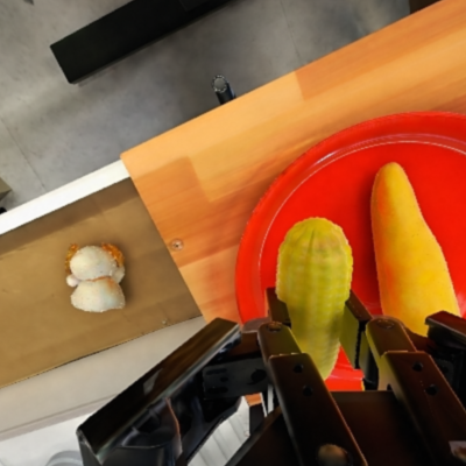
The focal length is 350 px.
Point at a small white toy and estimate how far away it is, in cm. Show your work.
Location: (103, 287)
Edge pixels: (94, 246), (96, 310)
Size in the image = sqrt((96 - 94)^2 + (310 - 246)^2) = 64 px
Physical size: about 5.5 cm
Distance from the camera = focal length * physical size / size in the image = 350 * 5.5 / 64 = 30.1 cm
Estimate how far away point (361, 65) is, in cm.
17.8
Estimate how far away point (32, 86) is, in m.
0.71
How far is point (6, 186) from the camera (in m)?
0.78
